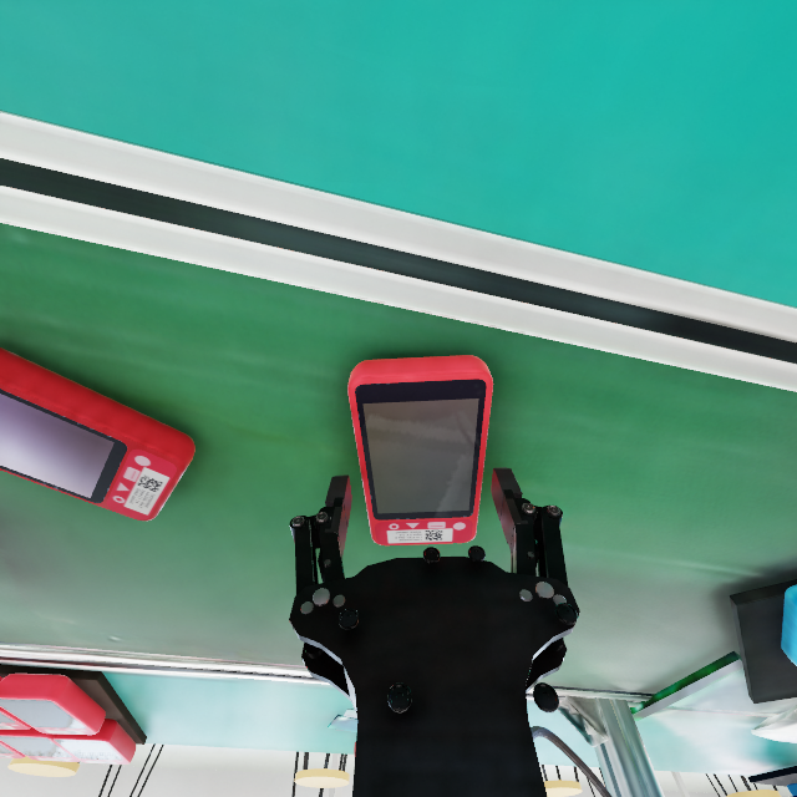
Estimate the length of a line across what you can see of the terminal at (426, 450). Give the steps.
Physical span ≈ 6.1 cm
Edges: (357, 454), (485, 448)
Span in the image = √((485 − 357)² + (454 − 448)²) = 128 px
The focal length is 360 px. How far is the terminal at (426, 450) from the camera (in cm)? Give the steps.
Depth = focal length × physical span / span in the image = 360 × 6.1 / 128 = 17.2 cm
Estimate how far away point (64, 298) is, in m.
0.152
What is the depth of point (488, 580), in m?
0.121
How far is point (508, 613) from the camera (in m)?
0.111
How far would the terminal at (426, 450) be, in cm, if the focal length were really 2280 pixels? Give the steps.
Depth = focal length × physical span / span in the image = 2280 × 6.1 / 128 = 108.7 cm
